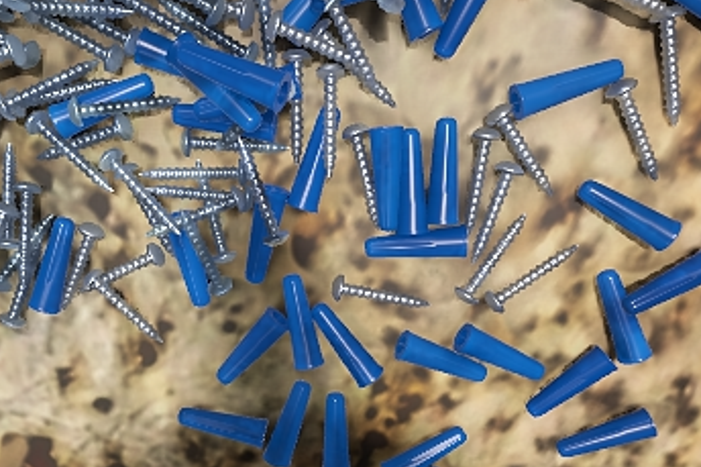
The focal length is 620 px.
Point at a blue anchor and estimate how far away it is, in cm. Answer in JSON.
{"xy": [274, 453], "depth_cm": 19.5}
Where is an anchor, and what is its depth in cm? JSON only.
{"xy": [683, 276], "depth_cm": 17.1}
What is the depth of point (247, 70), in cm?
14.3
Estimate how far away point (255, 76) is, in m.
0.142
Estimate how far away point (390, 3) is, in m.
0.140
